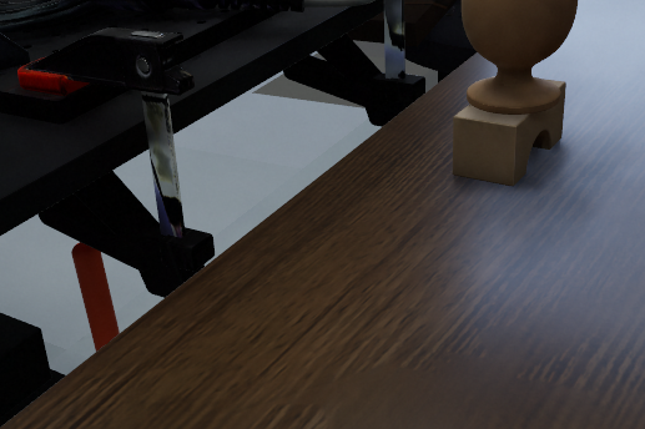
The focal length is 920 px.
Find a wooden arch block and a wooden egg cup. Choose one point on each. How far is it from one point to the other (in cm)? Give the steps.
Wooden arch block: pixel (502, 149), depth ~ 40.2 cm
Wooden egg cup: pixel (517, 23), depth ~ 38.1 cm
Difference in the image plane ~ 5.0 cm
Depth difference = 40.2 - 38.1 = 2.1 cm
Total distance = sqrt(difference in the image plane**2 + depth difference**2) = sqrt(5.0**2 + 2.1**2) = 5.4 cm
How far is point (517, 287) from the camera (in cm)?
33.7
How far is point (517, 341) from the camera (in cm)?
30.8
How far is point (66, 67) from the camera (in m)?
0.47
